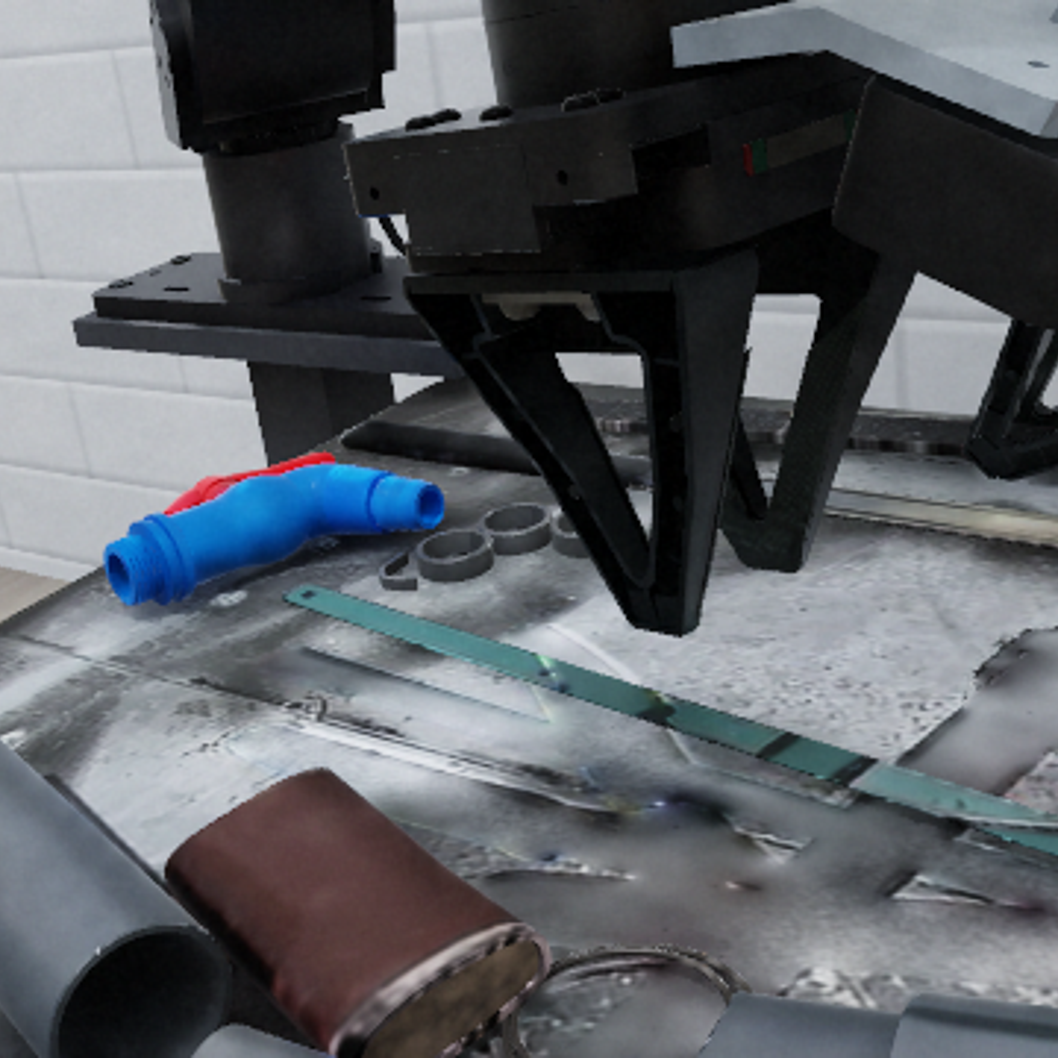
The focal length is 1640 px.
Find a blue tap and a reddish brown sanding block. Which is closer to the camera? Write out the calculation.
Blue tap: at (166, 542), depth ≈ 45.6 cm
Reddish brown sanding block: at (456, 968), depth ≈ 27.1 cm
Comparison: 27.1 < 45.6
Answer: reddish brown sanding block
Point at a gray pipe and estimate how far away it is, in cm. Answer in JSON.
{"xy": [30, 883], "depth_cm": 28.7}
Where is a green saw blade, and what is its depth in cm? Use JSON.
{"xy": [545, 668], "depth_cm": 39.2}
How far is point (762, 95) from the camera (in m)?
0.267
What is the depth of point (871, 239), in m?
0.239
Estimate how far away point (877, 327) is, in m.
0.308
